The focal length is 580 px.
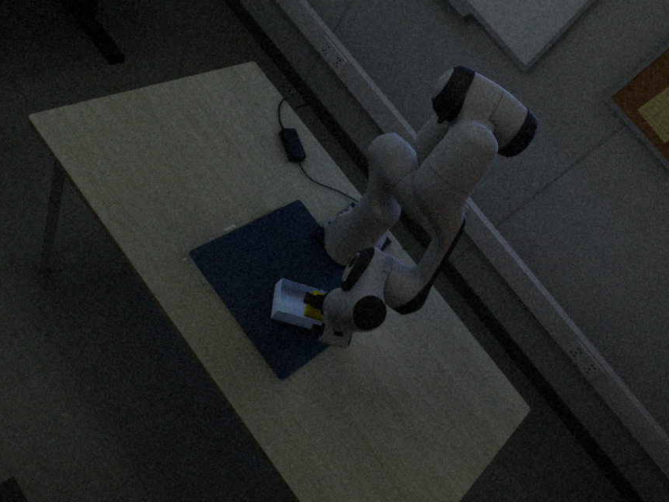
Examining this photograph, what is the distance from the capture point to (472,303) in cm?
284.9

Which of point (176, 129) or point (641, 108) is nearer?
point (176, 129)

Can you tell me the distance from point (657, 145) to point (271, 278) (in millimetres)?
1442

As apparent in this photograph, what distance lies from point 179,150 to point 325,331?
692mm

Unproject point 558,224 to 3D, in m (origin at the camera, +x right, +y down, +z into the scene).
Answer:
(0.924, -0.108, 2.389)

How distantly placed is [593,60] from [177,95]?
1437mm

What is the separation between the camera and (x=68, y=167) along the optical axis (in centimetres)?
141.7

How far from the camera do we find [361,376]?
1501mm

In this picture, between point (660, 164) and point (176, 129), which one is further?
point (660, 164)

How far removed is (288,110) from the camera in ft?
6.15

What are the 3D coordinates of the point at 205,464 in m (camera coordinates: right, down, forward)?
(-0.431, 0.712, 1.935)

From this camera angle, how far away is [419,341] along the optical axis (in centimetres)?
164.5

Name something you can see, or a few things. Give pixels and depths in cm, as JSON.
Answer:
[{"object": "power adapter", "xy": [294, 141], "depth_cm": 177.1}]

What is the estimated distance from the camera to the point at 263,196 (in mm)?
1650

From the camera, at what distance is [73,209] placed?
7.129 feet

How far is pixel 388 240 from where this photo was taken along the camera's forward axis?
1764mm

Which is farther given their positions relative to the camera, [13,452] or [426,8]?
[426,8]

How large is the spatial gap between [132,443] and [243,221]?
0.86m
